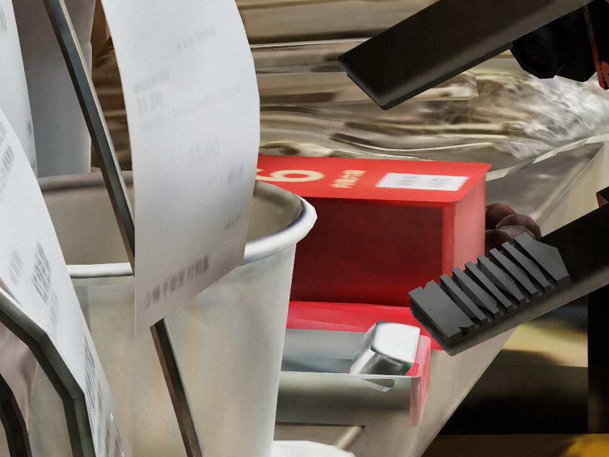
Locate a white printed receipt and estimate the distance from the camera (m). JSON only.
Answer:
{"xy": [189, 41], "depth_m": 0.524}

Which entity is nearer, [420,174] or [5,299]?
[5,299]

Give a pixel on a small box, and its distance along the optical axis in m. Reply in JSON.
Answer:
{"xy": [392, 355], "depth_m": 0.767}

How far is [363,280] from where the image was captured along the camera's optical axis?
33.62 inches

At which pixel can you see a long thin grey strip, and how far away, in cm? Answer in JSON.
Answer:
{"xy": [114, 169], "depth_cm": 60.2}

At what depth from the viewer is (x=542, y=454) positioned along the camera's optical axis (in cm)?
126.1

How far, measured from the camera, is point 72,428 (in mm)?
380

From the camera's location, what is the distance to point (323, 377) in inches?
30.17

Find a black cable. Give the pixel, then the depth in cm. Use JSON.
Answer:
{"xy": [12, 410], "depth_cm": 52.7}

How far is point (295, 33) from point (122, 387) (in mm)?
528

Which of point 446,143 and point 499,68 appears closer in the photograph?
point 446,143

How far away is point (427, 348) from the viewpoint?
2.590 ft

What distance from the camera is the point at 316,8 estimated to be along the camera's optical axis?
1224mm

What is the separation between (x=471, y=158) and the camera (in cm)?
100.7

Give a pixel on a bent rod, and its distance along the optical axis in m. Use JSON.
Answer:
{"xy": [77, 396], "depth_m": 0.379}

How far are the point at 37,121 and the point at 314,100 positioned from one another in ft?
0.522

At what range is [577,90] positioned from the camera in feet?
3.682

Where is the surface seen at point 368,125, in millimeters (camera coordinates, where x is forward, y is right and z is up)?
(1076, 27, 43)

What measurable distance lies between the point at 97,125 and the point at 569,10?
13.0cm

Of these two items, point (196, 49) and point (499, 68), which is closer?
point (196, 49)

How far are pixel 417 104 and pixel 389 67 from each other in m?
0.460

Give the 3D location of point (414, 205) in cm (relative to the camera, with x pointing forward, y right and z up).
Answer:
(84.2, 3.6, 0.8)
